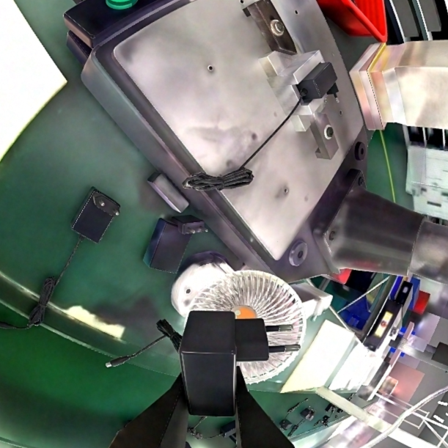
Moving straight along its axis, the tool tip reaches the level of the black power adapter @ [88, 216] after twelve centimetres.
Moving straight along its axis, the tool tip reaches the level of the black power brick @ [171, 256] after twenty centimetres.
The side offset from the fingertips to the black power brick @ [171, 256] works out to seven centimetres left.
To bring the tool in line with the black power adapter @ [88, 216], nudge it left.
